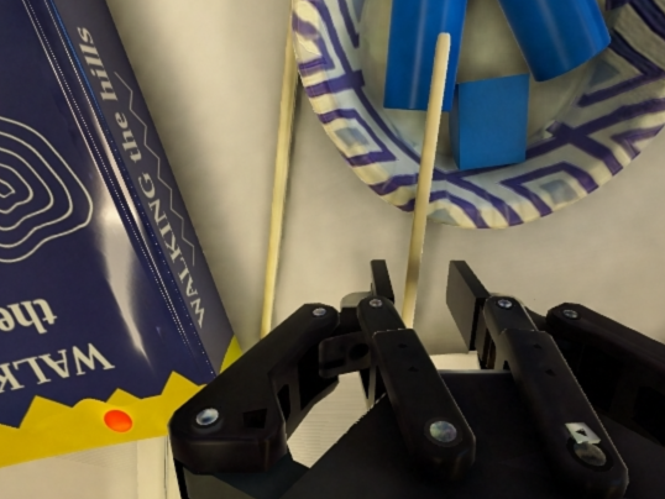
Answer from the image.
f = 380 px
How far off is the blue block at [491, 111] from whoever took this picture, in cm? Close to 15.8 centimetres.
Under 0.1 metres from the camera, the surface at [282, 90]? no
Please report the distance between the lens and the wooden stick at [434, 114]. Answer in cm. Maybe 13.0 centimetres.
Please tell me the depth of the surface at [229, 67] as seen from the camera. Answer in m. The depth is 0.174 metres.
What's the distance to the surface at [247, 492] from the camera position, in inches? 3.0 inches, roughly.
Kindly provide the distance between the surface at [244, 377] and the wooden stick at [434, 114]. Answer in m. Just about 0.103 metres.
